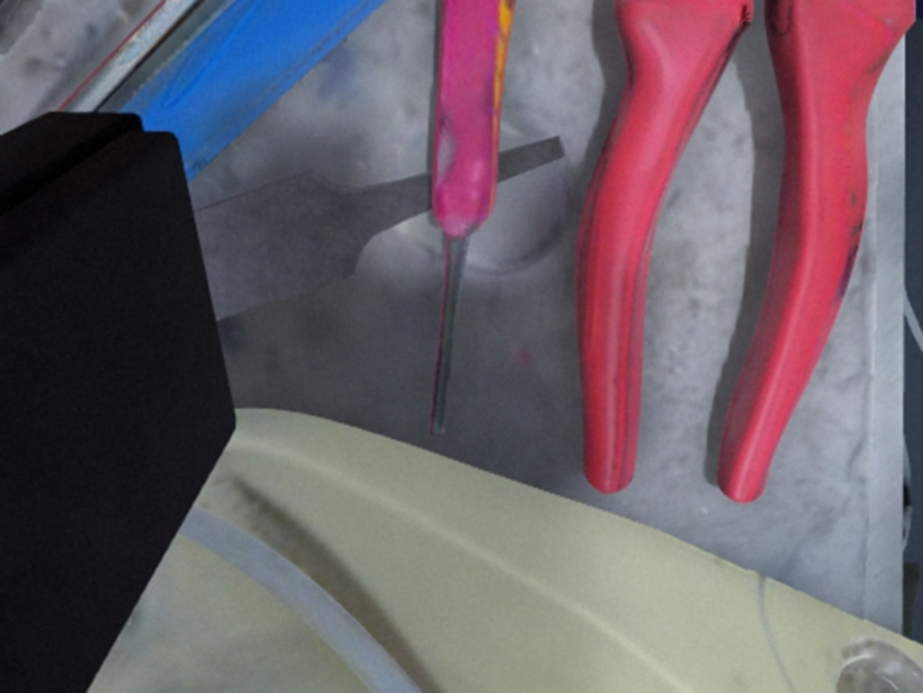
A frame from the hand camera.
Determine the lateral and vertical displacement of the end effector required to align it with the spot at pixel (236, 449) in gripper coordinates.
3.6 inches to the left, 4.5 inches down.

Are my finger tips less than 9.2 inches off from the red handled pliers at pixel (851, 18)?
Yes.

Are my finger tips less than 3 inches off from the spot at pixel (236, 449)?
No.

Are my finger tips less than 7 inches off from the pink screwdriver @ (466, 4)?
Yes.

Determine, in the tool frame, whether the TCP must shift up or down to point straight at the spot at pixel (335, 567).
Down.

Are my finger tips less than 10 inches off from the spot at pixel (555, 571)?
Yes.

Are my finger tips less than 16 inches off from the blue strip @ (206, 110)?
Yes.

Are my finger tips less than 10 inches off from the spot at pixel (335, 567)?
Yes.

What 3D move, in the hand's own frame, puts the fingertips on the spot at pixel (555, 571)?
0.3 inches to the left, 5.7 inches down, 4.1 inches forward.

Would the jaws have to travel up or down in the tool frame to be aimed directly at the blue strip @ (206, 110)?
Down.

